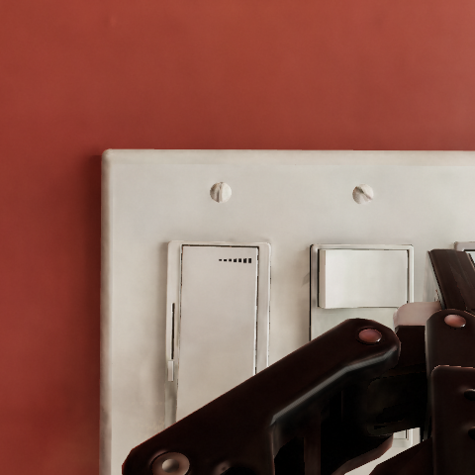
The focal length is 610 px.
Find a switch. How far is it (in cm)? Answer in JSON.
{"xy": [372, 273], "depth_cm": 19.4}
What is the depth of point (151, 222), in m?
0.197
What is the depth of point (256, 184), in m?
0.196
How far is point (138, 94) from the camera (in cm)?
20.4
